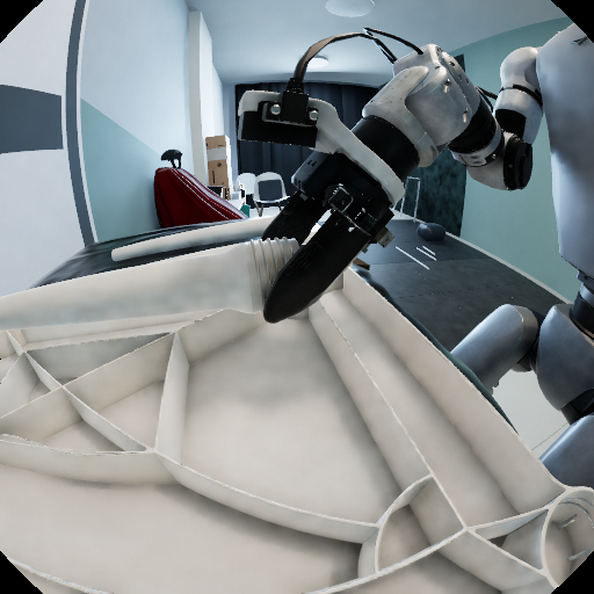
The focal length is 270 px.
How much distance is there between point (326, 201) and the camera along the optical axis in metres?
0.138

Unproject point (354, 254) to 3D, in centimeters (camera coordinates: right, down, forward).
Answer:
(3.1, -2.3, 14.2)

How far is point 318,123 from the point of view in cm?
11.9

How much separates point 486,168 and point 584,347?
0.227 metres

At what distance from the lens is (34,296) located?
140mm

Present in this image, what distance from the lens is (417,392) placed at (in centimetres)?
17.4

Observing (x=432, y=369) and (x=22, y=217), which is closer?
(x=432, y=369)

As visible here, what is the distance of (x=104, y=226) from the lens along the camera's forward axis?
34.95 inches

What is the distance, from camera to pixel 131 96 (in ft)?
3.126

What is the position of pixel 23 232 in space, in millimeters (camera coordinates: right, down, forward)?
(-733, -173, 439)

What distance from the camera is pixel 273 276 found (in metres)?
0.167

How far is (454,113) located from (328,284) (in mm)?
138

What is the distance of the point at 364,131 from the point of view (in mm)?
138

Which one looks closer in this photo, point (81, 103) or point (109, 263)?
point (109, 263)

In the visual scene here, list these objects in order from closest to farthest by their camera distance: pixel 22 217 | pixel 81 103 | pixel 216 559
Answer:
pixel 216 559
pixel 22 217
pixel 81 103

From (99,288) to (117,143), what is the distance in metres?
1.260

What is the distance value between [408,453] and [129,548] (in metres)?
0.154
